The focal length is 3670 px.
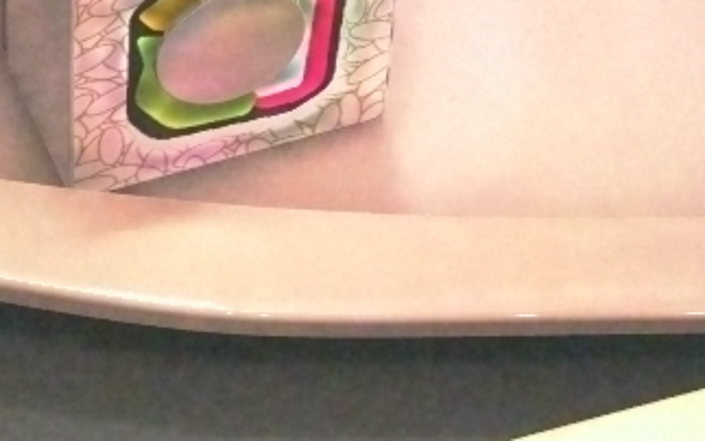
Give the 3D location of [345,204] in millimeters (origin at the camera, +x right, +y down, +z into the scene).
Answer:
(-1, -2, 397)

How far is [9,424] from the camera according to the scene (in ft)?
1.244

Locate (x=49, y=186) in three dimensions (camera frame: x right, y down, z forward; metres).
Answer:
(-0.032, -0.004, 0.383)

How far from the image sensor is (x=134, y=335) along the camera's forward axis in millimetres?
387

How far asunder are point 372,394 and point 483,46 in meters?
0.049

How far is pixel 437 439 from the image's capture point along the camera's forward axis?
15.00 inches

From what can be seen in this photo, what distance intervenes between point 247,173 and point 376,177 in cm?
1.4

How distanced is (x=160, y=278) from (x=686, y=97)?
6.9 cm

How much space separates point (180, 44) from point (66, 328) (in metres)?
0.033

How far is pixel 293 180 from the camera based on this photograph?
0.399 metres

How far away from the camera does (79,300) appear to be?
14.76 inches

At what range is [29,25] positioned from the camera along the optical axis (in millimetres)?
390

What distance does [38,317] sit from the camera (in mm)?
388

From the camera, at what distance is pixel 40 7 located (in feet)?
1.256

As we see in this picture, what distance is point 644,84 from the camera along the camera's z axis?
0.411m

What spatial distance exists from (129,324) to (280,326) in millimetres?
21

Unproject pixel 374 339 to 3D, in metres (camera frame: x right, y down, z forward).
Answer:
(0.002, 0.013, 0.389)
